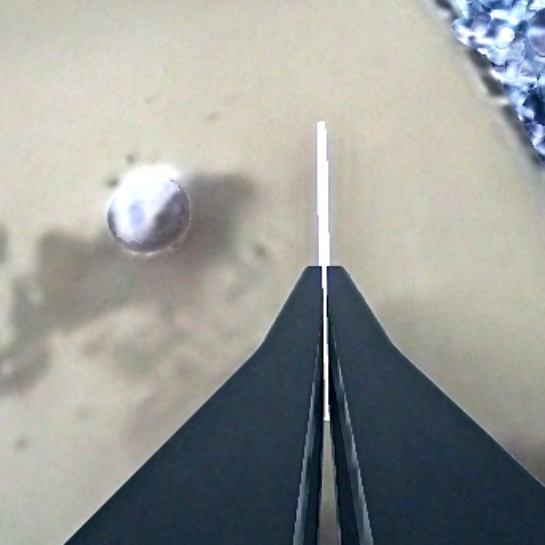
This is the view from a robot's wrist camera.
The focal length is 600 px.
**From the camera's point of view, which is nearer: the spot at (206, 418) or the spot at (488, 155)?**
Looking at the spot at (206, 418) and the spot at (488, 155), the camera sits closer to the spot at (206, 418).

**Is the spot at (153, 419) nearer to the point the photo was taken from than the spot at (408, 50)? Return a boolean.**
True

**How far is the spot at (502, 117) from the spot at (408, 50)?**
The segment joining the spot at (502, 117) and the spot at (408, 50) has a length of 3.2 cm.

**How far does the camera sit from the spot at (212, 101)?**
The distance between the camera and the spot at (212, 101) comes out to 15.8 cm.

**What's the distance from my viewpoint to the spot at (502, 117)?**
The spot at (502, 117) is at a depth of 15.0 cm.

